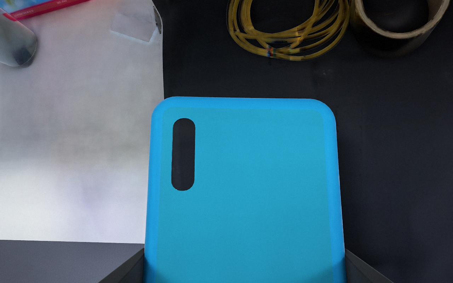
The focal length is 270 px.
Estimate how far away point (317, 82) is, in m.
0.152
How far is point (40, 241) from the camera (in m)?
1.240
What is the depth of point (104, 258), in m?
1.139
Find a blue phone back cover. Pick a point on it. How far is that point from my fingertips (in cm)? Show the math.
Where the fingertips would meet: at (242, 260), depth ≈ 10.5 cm
Blue phone back cover: at (249, 208), depth ≈ 9.6 cm
Forward = object depth - fingertip depth = 9.6 - 10.5 = -0.9 cm
Right of the fingertips ≈ 0.2 cm
Down from the fingertips ≈ -2.2 cm
Straight-line distance = √(forward² + right² + down²) = √((-0.9)² + 0.2² + (-2.2)²) = 2.4 cm
